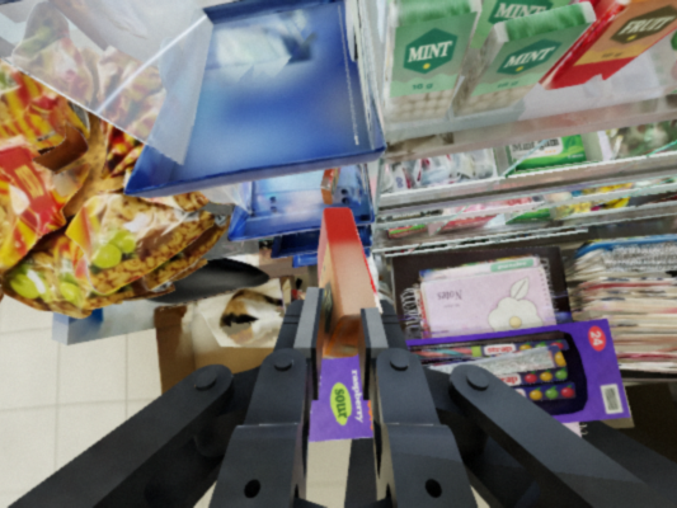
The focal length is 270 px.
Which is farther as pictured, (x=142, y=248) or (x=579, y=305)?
(x=579, y=305)

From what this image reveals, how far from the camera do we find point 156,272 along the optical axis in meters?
0.315

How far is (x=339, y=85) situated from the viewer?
0.735ft

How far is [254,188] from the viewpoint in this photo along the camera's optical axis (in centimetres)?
34.9

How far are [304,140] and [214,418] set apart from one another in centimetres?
18.7

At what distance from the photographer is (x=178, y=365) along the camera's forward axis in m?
0.952

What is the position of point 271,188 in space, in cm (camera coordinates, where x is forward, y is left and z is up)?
(34.5, 8.6, 8.4)

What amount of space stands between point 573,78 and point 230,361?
1.140 metres

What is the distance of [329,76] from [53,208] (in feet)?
1.142

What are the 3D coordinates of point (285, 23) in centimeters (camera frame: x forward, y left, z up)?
(26.6, 5.3, 22.7)

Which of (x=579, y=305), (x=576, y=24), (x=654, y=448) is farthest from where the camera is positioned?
(x=654, y=448)

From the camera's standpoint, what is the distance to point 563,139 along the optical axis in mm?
292

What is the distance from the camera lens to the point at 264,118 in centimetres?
21.9

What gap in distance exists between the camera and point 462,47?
126 millimetres

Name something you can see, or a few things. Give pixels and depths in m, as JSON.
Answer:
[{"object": "red orange candy box", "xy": [348, 296], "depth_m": 0.101}, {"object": "snack bag", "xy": [14, 206], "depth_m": 0.316}, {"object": "green mint box", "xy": [421, 27], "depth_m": 0.116}, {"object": "purple candy box", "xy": [601, 403], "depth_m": 0.397}]

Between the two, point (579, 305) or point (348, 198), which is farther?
point (579, 305)

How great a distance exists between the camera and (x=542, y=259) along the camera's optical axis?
0.494m

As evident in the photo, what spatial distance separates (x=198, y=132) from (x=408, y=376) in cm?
23.9
